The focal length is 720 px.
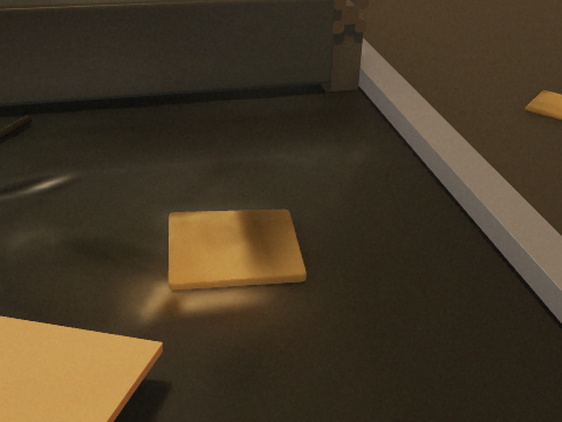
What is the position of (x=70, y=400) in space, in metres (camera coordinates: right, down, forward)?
(-0.052, 0.047, 0.182)

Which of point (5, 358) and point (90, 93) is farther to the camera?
point (90, 93)

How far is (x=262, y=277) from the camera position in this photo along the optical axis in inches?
10.50

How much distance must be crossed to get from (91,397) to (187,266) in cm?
9.2

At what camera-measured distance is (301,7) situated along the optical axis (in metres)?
0.387

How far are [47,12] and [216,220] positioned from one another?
5.75 inches

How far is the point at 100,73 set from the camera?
1.245 ft

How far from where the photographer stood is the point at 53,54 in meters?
0.369

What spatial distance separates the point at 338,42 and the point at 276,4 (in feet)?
0.148

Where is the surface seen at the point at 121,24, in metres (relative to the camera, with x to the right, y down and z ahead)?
(-0.081, -0.094, 0.369)

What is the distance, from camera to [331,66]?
0.411m

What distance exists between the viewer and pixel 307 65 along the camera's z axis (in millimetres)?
405

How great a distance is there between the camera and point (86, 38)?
36.8 cm

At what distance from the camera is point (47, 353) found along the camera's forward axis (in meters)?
0.199

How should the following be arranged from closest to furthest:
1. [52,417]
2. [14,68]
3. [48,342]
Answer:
[52,417] → [48,342] → [14,68]

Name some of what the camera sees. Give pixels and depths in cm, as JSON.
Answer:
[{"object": "small tan rectangular block", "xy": [218, 264], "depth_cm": 27.3}]

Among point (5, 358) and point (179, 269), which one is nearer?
point (5, 358)
